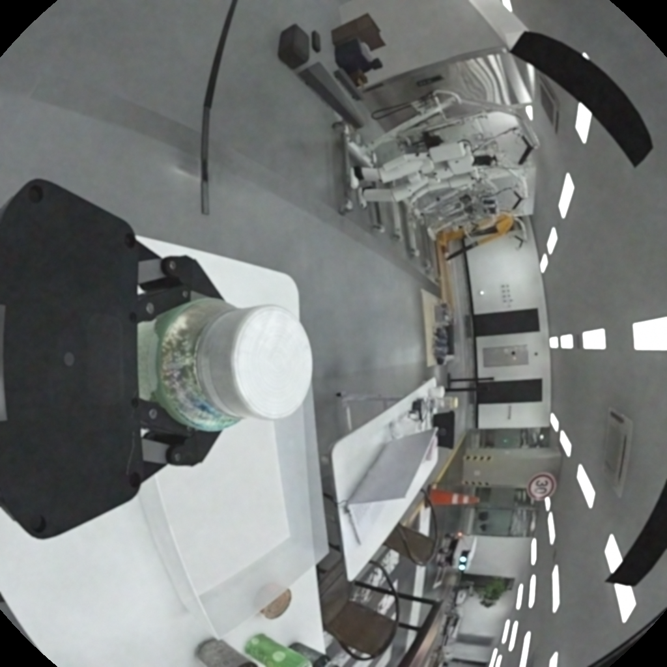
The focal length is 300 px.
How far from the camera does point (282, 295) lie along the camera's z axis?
545mm

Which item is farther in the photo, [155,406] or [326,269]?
[326,269]

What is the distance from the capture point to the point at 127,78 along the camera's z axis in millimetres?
796

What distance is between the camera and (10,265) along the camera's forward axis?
0.106 ft

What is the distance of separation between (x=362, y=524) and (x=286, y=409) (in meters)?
1.047

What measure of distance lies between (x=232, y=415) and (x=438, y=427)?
184.9cm

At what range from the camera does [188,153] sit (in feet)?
3.802

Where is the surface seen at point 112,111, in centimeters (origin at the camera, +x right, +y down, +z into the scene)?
(-96.4, -96.7, 78.4)

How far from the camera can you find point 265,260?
1.596m

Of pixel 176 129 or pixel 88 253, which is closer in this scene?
pixel 88 253

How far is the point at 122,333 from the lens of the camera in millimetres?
67

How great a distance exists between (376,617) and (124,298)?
6.670ft

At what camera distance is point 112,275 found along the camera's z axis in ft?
0.207

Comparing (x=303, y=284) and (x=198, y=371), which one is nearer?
(x=198, y=371)

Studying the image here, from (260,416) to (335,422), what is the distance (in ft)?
6.715

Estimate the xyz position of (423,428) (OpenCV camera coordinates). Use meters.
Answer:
(0.503, 0.533, 1.569)

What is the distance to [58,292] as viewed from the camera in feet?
0.150

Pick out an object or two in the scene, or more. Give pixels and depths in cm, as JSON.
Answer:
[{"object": "chair", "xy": [351, 615], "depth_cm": 118.0}, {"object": "laptop", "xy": [406, 453], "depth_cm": 94.8}]
